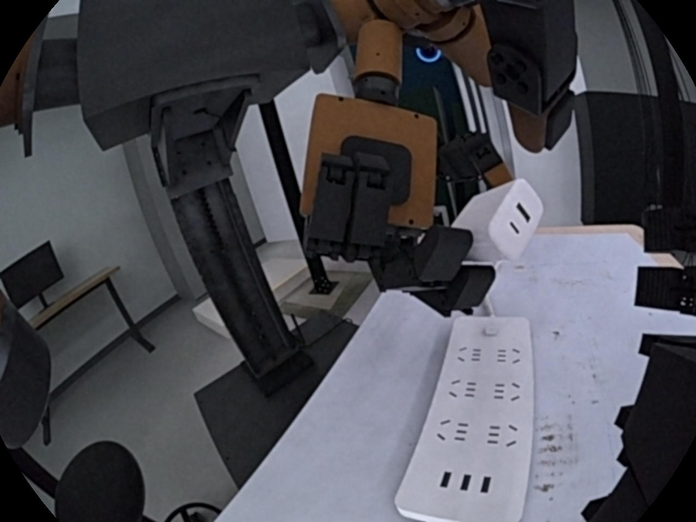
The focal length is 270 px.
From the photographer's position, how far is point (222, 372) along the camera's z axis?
132.6cm

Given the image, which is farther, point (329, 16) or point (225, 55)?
point (329, 16)

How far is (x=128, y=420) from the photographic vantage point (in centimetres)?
100.4

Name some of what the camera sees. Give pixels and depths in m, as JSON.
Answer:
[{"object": "white power strip", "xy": [464, 455], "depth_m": 0.140}, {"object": "white usb wall charger", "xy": [505, 224], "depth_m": 0.121}]

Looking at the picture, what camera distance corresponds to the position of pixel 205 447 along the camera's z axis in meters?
0.854

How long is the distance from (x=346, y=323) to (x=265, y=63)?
2.379 ft

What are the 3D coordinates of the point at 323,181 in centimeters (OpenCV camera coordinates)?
(-1.7, -5.5, 18.0)

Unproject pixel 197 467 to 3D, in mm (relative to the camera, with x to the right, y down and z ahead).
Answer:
(-622, 854, 753)

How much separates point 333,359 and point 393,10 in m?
0.738

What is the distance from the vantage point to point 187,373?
1368 millimetres

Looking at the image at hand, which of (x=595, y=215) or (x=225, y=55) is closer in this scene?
(x=225, y=55)

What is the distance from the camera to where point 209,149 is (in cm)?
45.2

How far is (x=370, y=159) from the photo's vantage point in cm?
19.6

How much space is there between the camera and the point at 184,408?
1090 mm

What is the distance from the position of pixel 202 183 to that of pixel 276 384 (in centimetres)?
50.9

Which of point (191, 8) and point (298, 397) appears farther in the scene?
point (298, 397)

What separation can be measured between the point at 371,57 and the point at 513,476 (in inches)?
14.69

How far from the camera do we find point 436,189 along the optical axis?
191.1 cm
